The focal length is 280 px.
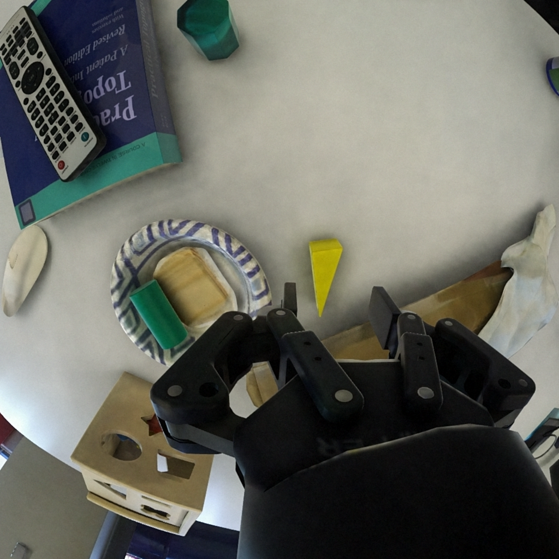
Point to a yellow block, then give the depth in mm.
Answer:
(326, 270), 225 mm

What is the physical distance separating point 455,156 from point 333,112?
12.0cm

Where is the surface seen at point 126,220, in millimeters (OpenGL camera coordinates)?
(-146, 56, -242)

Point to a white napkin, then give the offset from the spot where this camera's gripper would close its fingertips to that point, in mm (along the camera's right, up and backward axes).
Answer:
(534,281), offset (207, 8, -21)

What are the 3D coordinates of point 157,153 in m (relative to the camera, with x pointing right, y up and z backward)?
(-0.088, 0.091, -0.179)

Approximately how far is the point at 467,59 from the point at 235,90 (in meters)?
0.222

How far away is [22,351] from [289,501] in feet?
1.698

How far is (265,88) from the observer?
197 mm

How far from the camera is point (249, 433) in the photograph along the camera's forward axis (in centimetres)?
6.7

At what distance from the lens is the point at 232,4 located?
16.3 centimetres

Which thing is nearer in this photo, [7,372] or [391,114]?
[391,114]

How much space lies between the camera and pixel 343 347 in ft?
0.778

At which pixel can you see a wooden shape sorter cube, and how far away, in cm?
(97, 456), 20.1 cm

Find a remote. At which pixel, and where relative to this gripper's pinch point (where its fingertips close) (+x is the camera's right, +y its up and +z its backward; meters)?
[46, 78], offset (-0.216, 0.169, 0.042)

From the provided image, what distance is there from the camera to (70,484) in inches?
40.52

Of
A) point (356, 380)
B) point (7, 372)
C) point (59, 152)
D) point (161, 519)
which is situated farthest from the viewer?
point (7, 372)

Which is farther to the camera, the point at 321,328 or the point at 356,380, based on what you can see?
the point at 321,328

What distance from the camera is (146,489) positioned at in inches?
7.76

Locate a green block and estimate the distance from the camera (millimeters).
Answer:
(147, 296), 228 millimeters

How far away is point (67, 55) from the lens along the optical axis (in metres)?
0.140

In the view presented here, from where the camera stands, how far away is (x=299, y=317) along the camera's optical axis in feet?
0.906

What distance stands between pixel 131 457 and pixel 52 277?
274mm
